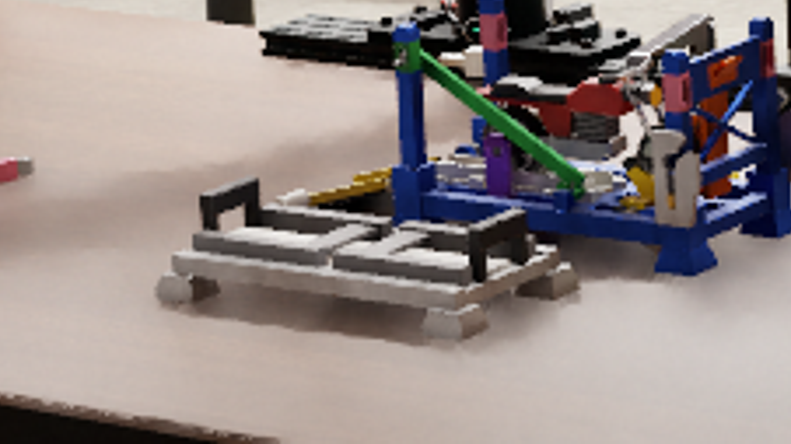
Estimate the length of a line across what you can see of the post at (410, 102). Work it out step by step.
True size ≈ 9.1 cm
Edges: (406, 24), (414, 167)
Size in the image = sqrt((414 - 406)^2 + (167 - 24)^2) = 143 px
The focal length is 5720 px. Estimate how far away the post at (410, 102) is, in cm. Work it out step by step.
Depth = focal length * true size / size in the image = 5720 * 9.1 / 143 = 364.0 cm
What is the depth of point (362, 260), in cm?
340.9
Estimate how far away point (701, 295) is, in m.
3.413
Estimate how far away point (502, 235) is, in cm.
338.8
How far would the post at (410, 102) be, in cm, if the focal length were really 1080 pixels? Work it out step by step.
Depth = focal length * true size / size in the image = 1080 * 9.1 / 143 = 68.7 cm
